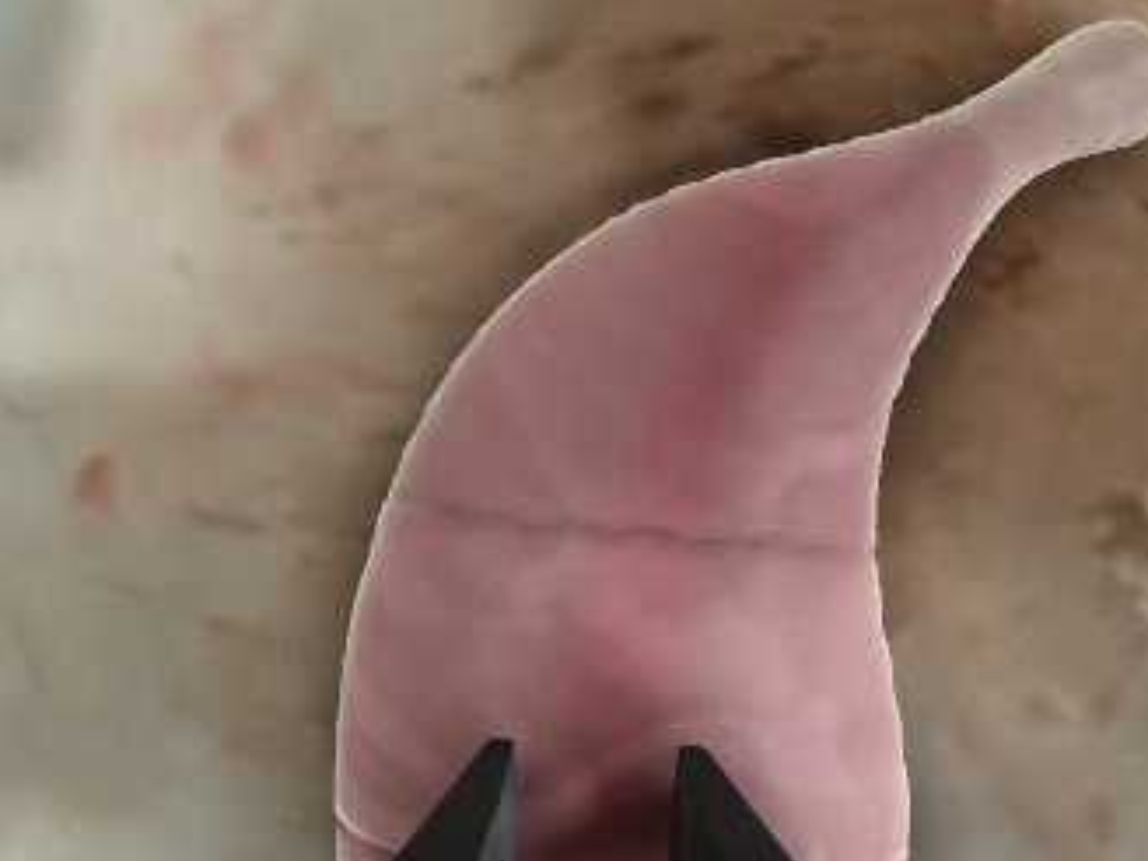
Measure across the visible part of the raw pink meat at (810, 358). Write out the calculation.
Physical span ≈ 5.3 cm
Edges: (736, 168), (874, 522)
Apparent span = sqrt((874 - 736)^2 + (522 - 168)^2) = 380 px
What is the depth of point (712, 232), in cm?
11.8
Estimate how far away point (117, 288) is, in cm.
14.3
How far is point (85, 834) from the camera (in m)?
0.139
